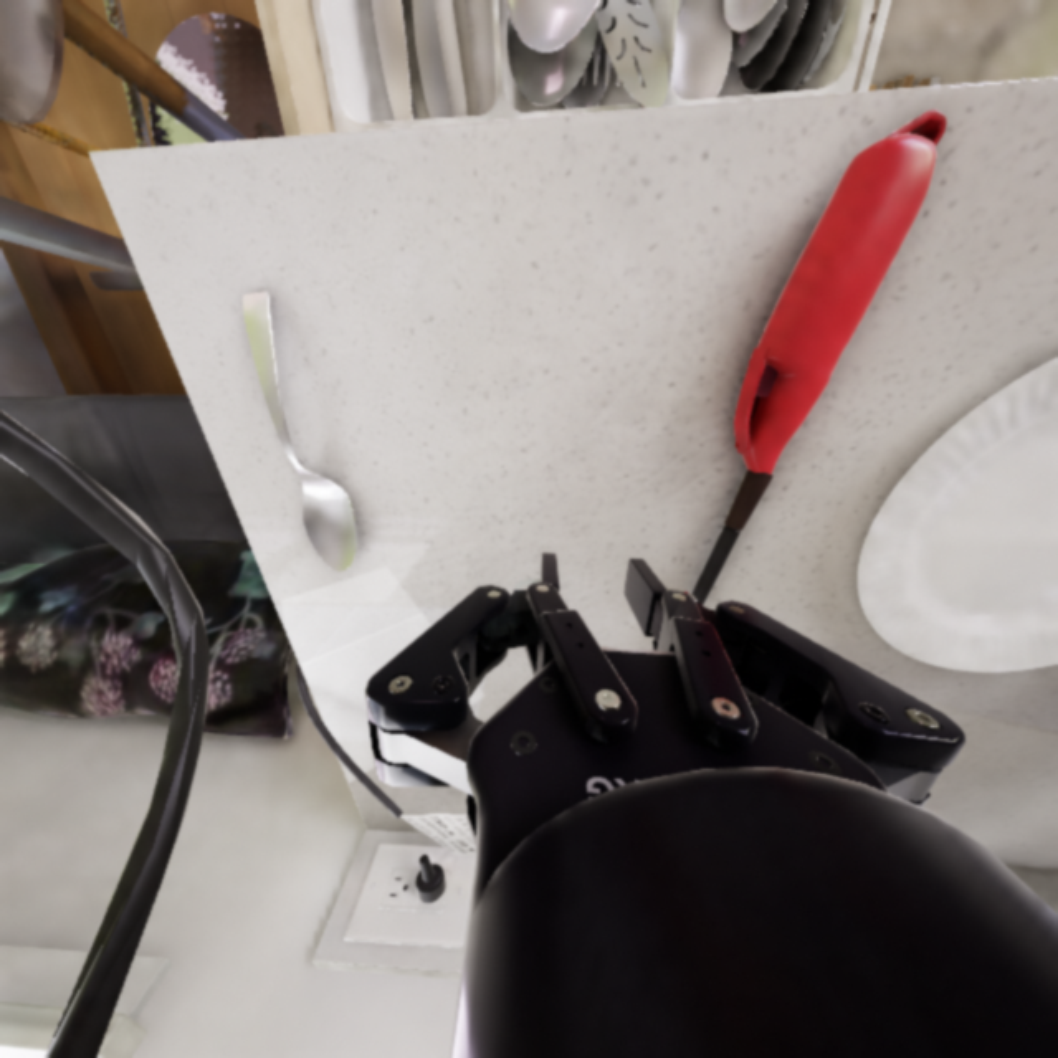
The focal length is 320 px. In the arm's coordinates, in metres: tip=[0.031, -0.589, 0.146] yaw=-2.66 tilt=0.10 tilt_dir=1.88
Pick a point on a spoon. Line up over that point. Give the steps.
Spoon: pixel (319, 498)
Spot straight below the gripper: (578, 525)
Gap right in the image ≈ -0.187 m
Gap up in the image ≈ 0.007 m
Image right, in the arm's axes = (cos(yaw), sin(yaw)) = (cos(-2.66), sin(-2.66)) = (-0.886, -0.463)
Image up, in the arm's axes = (-sin(yaw), cos(yaw)) = (0.463, -0.886)
Move = gap right × image right + gap up × image up = -0.187 × (-0.886, -0.463) + 0.007 × (0.463, -0.886) = (0.169, 0.080) m
Target = tip + move = (0.031, -0.589) + (0.169, 0.080) = (0.200, -0.509) m
Length of the move = √(0.169² + 0.080²) = 0.187 m
Lined up before moving (within 0.02 m)? 0.187 ≥ 0.02, so no
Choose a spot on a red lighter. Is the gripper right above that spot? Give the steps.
Red lighter: pixel (872, 212)
Spot straight below the gripper: (578, 525)
Gap right in the image ≈ 0.104 m
Gap up in the image ≈ 0.165 m
Image right, in the arm's axes = (cos(yaw), sin(yaw)) = (cos(-2.66), sin(-2.66)) = (-0.886, -0.463)
Image up, in the arm's axes = (-sin(yaw), cos(yaw)) = (0.463, -0.886)
Move = gap right × image right + gap up × image up = 0.104 × (-0.886, -0.463) + 0.165 × (0.463, -0.886) = (-0.016, -0.194) m
Target = tip + move = (0.031, -0.589) + (-0.016, -0.194) = (0.015, -0.783) m
Length of the move = √((-0.016)² + (-0.194)²) = 0.195 m
Lined up (within 0.02 m)? 0.195 ≥ 0.02, so no
